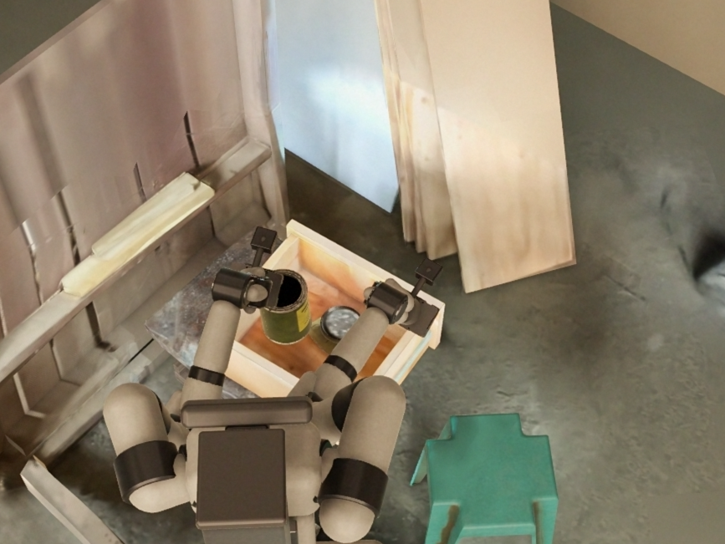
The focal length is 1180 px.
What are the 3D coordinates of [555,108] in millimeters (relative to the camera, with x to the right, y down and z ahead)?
(478, -406, 2934)

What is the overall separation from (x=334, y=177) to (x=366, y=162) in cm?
13.6

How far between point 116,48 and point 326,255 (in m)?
0.613

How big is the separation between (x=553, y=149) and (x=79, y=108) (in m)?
1.218

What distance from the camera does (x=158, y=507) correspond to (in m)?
1.716

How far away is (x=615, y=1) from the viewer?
3.522 m

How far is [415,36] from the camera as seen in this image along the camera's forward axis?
110.40 inches

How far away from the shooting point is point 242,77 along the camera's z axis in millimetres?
2752

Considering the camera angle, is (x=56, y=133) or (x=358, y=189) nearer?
(x=56, y=133)

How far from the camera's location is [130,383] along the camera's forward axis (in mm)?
1774

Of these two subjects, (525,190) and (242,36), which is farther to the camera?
(525,190)

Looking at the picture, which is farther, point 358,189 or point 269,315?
point 358,189

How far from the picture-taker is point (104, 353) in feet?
9.377

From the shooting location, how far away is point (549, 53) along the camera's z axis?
287.2cm

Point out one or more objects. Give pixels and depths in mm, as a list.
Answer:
- leaning wooden board (408,157): 2991 mm
- green plastic stool (478,490): 2421 mm

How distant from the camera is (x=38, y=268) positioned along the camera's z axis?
2.527 metres

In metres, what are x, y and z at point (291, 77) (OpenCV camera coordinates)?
(-0.192, -0.527, 3.204)

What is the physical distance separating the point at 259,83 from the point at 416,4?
0.410 m
